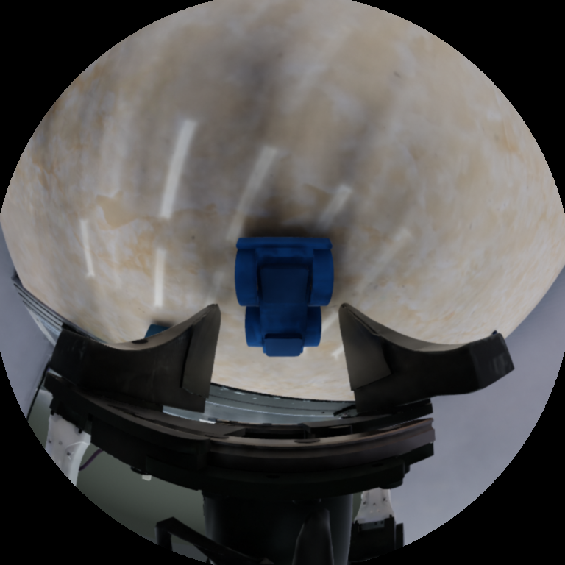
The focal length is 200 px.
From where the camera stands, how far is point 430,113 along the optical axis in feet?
0.213

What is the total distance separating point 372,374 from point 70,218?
0.254 meters

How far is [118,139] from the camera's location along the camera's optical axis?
7.2 centimetres

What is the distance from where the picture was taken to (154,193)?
100mm

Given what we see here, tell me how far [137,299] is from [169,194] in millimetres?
116

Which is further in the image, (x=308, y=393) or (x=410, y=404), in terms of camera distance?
(x=308, y=393)

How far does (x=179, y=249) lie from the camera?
12.7 cm

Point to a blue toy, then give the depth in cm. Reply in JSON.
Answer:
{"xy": [290, 312], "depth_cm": 13.3}

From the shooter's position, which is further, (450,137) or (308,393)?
(308,393)

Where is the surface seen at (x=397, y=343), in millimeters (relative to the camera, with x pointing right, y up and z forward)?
(49, -26, 74)

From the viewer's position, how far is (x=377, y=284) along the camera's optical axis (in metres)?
0.150

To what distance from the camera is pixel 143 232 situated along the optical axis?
0.117 m

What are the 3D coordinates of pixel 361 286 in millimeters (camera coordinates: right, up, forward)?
(63, -3, 151)

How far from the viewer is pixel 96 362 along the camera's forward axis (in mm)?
35

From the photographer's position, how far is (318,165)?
0.311 ft

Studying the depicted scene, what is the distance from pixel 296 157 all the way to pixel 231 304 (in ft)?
0.397

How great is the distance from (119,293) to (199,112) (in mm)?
177

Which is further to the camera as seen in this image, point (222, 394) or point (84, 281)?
point (222, 394)
